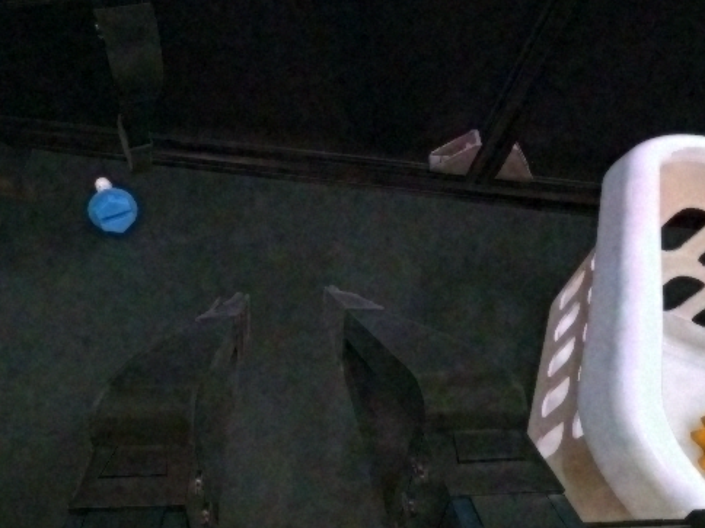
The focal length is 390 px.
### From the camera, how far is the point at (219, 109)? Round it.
It's 31 cm away.

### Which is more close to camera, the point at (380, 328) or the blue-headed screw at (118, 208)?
The point at (380, 328) is nearer.

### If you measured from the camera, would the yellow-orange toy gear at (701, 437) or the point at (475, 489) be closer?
Pretty sure it's the point at (475, 489).

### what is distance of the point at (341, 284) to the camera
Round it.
Roughly 28 cm from the viewpoint.

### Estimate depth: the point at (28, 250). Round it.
24 cm.

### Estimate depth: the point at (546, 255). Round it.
It's about 33 cm away.

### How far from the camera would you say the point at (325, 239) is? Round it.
30 cm from the camera.

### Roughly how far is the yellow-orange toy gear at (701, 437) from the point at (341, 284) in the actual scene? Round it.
About 21 cm apart.

